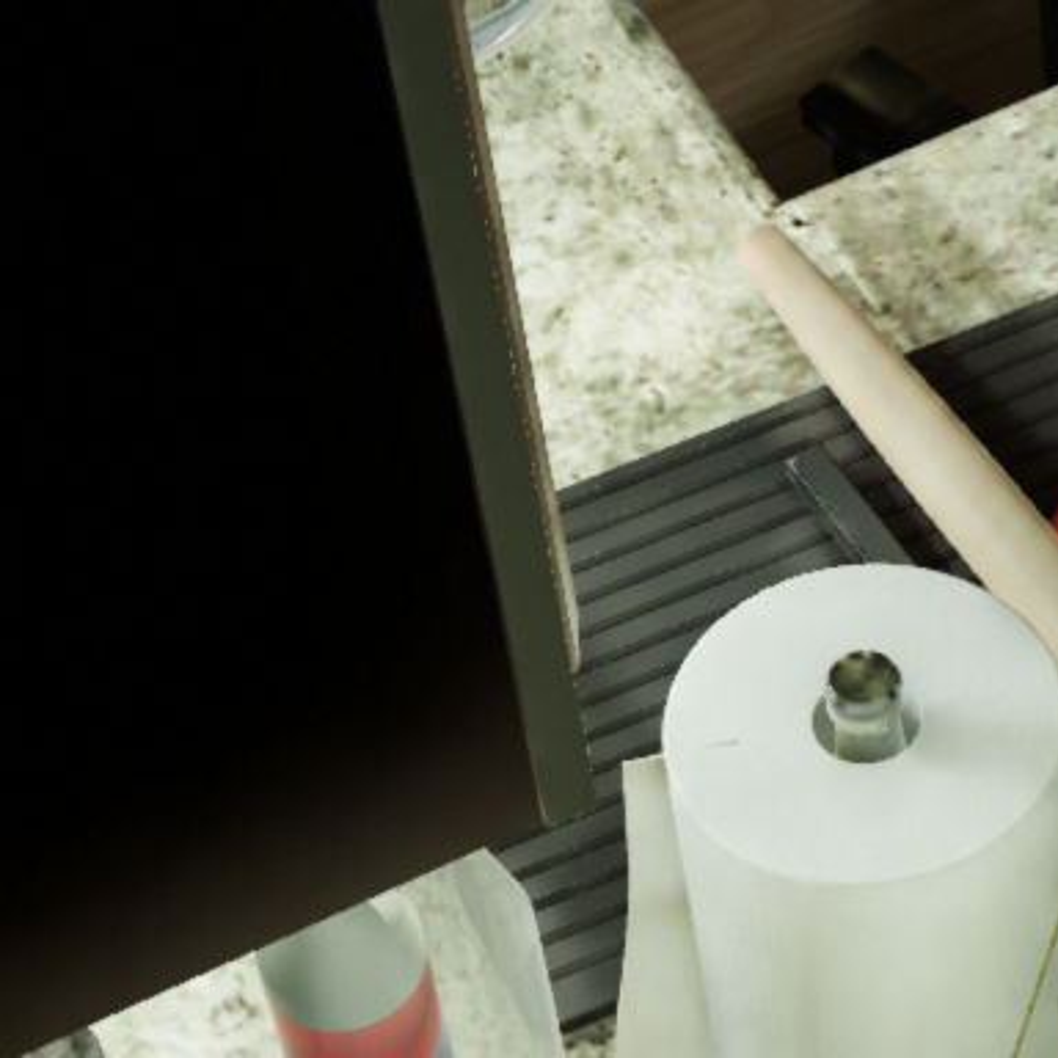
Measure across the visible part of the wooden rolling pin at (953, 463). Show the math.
Physical size ≈ 4.0 cm
Edge pixels: (914, 497), (980, 442)
Apparent size = √((980 − 914)² + (497 − 442)²) = 86 px
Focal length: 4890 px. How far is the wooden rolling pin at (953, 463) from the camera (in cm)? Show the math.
Depth = focal length × physical size / apparent size = 4890 × 4.0 / 86 = 227.4 cm
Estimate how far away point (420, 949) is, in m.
1.862
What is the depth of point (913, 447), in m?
2.303
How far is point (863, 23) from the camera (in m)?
3.855
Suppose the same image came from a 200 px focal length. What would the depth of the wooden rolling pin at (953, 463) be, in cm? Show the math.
Depth = focal length × physical size / apparent size = 200 × 4.0 / 86 = 9.3 cm
